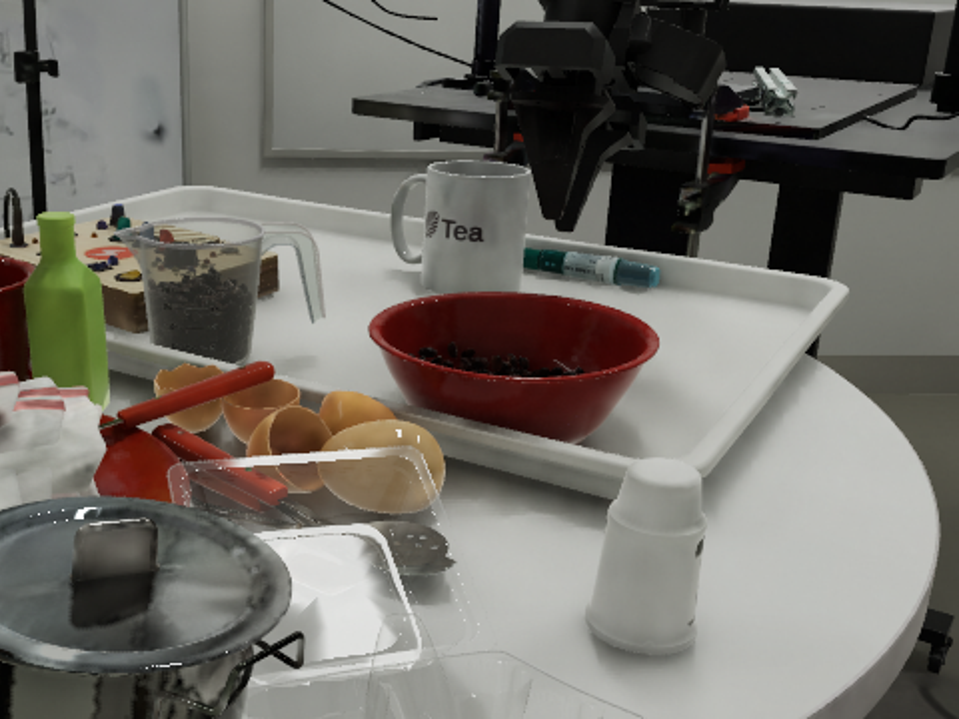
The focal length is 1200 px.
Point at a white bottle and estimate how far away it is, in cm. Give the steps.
Location: (634, 550)
Opposite edges: (638, 652), (656, 457)
Apparent span = sqrt((656 - 638)^2 + (652 - 457)^2) = 196 px
True span: about 7.8 cm
Distance from the camera = focal length * true span / apparent span = 1200 * 7.8 / 196 = 47.8 cm
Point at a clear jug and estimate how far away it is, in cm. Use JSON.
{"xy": [202, 278], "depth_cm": 74.3}
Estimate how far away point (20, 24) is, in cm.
249.1
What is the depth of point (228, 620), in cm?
33.1
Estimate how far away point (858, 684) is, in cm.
46.9
